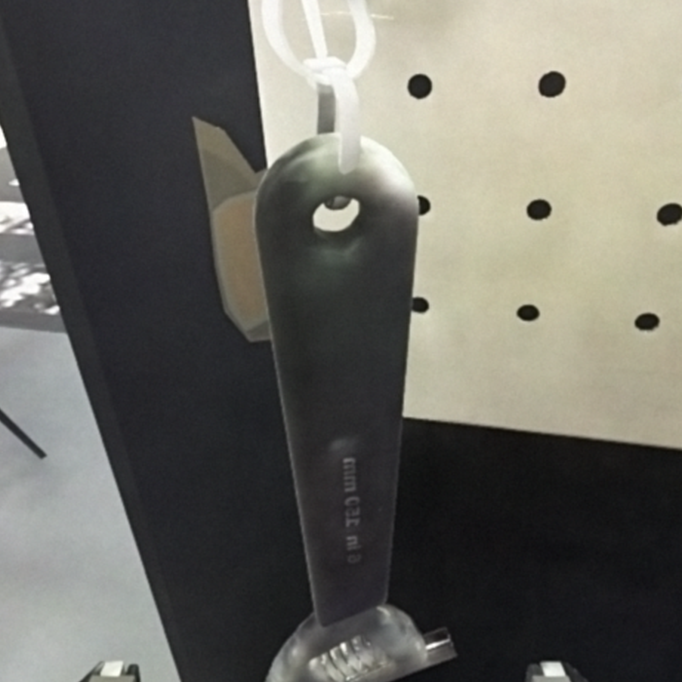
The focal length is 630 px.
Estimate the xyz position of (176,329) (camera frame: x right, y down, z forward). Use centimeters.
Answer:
(-6.5, -0.5, 25.0)

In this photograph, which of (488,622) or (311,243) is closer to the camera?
(311,243)

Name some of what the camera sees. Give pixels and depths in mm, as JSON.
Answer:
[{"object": "adjustable wrench", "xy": [343, 462], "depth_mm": 104}]

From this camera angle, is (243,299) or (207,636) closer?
(243,299)

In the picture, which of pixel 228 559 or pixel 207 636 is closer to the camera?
pixel 228 559

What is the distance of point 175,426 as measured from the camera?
0.911 feet

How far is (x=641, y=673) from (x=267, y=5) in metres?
0.34

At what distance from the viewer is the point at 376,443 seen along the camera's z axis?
4.04 inches

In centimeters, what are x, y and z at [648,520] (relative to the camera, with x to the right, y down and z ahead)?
(12.3, 7.1, 25.5)

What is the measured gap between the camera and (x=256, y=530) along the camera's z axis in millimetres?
307

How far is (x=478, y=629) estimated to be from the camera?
0.31 m

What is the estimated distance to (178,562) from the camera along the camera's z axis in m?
0.33

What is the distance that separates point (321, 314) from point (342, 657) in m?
0.09

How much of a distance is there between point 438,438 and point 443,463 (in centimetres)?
1.3

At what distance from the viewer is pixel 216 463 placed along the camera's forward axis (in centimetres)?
28.7

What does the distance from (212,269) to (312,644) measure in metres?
0.14

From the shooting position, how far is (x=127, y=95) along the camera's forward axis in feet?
0.66

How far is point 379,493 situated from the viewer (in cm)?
11.0
